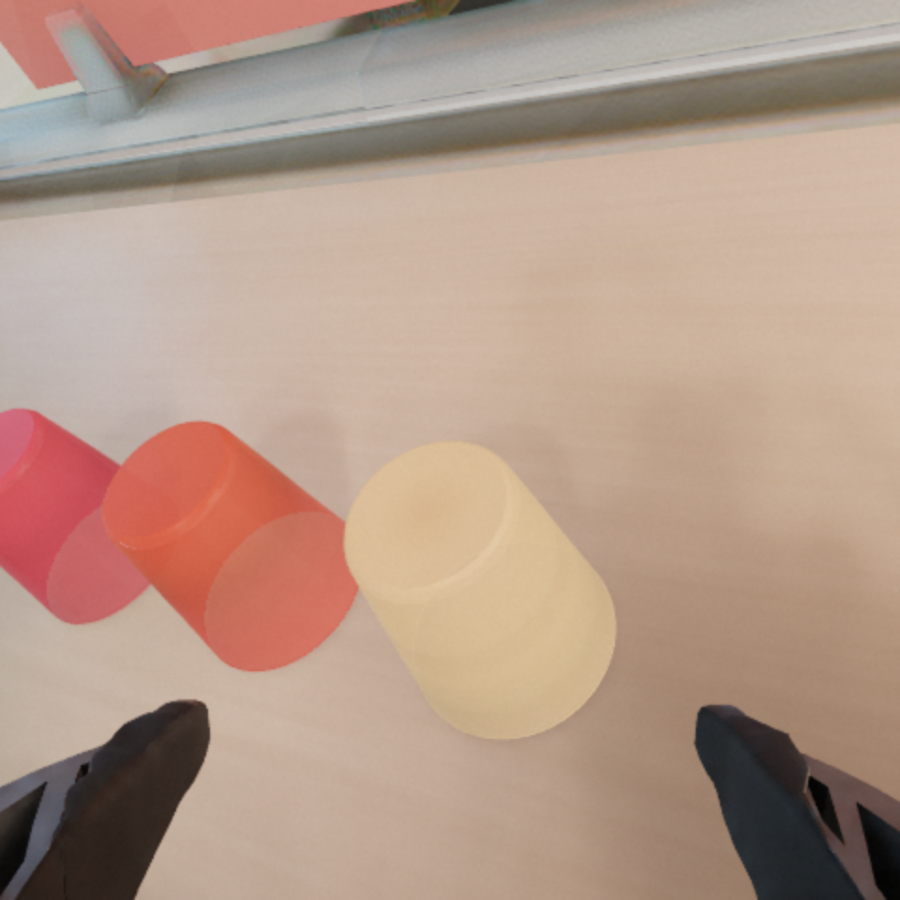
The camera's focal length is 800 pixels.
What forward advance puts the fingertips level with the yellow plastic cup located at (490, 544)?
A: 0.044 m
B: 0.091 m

B

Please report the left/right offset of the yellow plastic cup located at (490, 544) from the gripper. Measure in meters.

0.012 m right

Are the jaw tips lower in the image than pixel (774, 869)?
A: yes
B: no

B

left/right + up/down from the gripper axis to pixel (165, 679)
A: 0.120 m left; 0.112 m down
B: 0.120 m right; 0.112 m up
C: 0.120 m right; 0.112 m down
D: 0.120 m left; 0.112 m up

A

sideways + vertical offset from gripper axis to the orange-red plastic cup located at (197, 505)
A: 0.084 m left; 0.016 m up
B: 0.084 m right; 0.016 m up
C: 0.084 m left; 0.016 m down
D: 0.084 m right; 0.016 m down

C

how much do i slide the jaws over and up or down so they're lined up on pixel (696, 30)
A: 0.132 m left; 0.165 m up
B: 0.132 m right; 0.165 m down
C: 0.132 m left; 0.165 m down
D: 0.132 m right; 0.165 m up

D

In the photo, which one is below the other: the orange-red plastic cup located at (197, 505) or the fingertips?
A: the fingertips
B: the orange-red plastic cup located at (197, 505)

A

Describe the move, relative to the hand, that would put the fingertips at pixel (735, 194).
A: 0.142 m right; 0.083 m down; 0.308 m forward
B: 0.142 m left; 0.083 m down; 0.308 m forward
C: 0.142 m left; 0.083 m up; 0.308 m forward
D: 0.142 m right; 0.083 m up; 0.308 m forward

D

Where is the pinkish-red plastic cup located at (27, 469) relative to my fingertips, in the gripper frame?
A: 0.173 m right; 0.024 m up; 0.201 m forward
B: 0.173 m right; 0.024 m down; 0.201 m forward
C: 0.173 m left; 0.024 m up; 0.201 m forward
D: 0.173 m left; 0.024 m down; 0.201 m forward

D

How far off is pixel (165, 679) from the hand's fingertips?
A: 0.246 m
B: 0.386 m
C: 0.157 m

A

